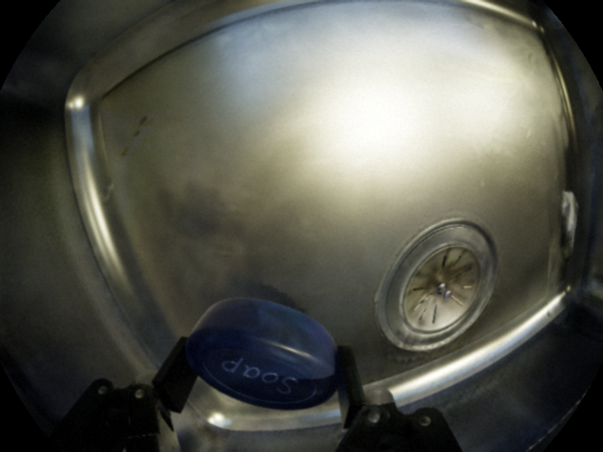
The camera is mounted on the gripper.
To center the gripper on the sink strainer at column 435, row 276, go left or right? Right.
Still short of the sink strainer at column 435, row 276 after the jaws advance 96 millimeters straight ahead? Write 1 for yes and 0 for no. 0
